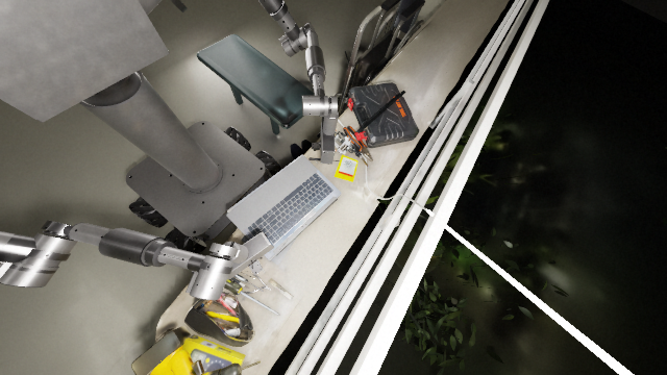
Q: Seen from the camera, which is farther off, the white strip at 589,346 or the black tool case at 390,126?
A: The black tool case.
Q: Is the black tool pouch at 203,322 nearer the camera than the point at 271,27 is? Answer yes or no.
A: Yes.
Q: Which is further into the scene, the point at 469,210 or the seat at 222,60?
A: The point at 469,210.
